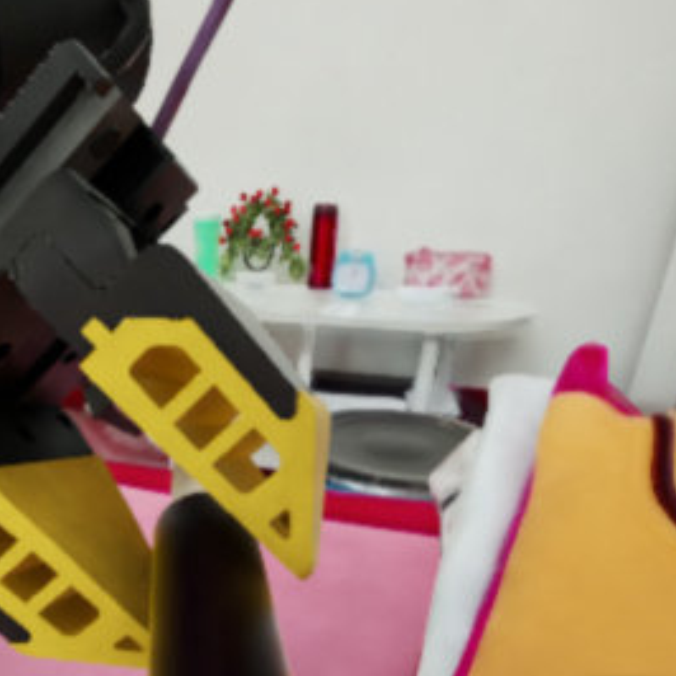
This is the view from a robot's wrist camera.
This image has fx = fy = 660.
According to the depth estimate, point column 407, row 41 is 188 centimetres from the camera.
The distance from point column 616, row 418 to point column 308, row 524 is 27 centimetres.
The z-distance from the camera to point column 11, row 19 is 18 centimetres.
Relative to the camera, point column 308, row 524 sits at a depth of 12 centimetres.
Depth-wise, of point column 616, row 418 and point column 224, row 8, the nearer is point column 224, row 8.
